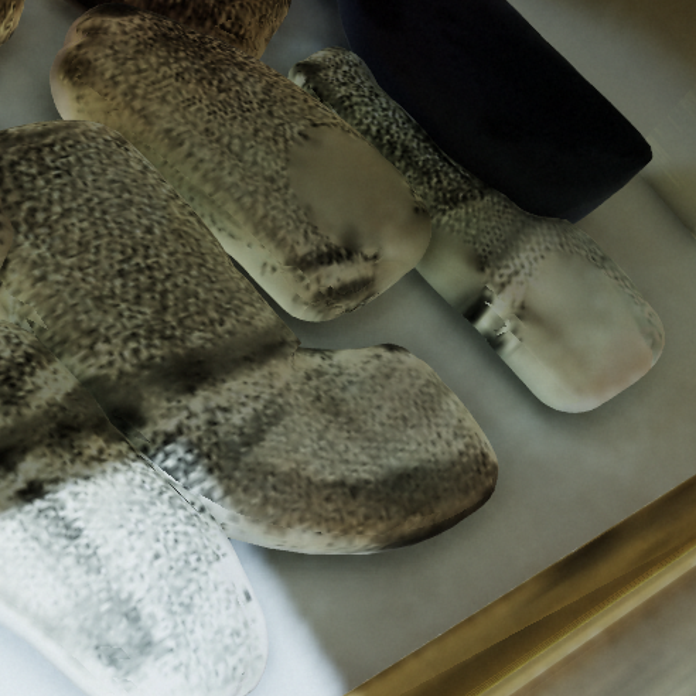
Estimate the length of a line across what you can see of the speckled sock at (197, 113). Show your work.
Real span ≈ 15.9 cm
Opposite edges: (82, 14), (394, 283)
Span in the image = √((394 - 82)² + (283 - 14)²) = 412 px
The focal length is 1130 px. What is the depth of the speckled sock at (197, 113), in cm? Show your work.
Depth = focal length · real span / span in the image = 1130 · 15.9 / 412 = 43.6 cm
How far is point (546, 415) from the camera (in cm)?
44.3
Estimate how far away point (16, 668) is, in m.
0.32
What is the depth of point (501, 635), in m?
0.20
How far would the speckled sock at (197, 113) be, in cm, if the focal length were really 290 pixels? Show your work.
Depth = focal length · real span / span in the image = 290 · 15.9 / 412 = 11.2 cm
